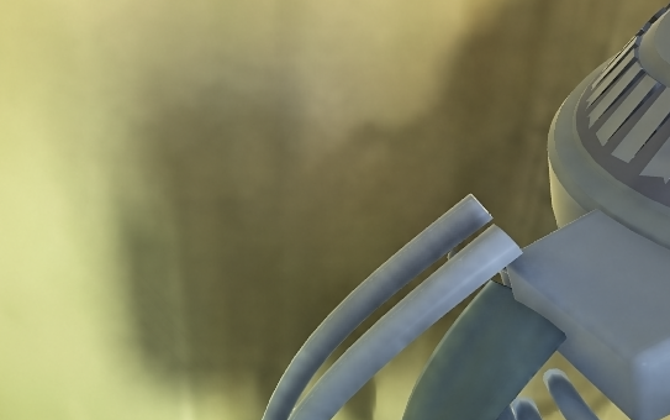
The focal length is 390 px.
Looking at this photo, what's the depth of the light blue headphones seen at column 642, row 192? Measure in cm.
The camera is separated from the light blue headphones seen at column 642, row 192 by 5.7 centimetres.
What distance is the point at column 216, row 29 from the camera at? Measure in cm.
The camera depth at the point at column 216, row 29 is 11.0 centimetres.
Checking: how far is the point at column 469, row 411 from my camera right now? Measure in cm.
Looking through the camera, the point at column 469, row 411 is about 6.4 centimetres away.
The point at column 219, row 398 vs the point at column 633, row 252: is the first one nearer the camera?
Nope
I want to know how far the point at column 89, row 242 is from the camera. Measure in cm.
The distance from the camera to the point at column 89, row 242 is 12.0 centimetres.
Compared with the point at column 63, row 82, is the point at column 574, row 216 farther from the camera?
Nope
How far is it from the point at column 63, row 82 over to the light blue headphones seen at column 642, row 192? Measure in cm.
A string stretched from the point at column 63, row 82 to the light blue headphones seen at column 642, row 192 would measure 13.3 centimetres.
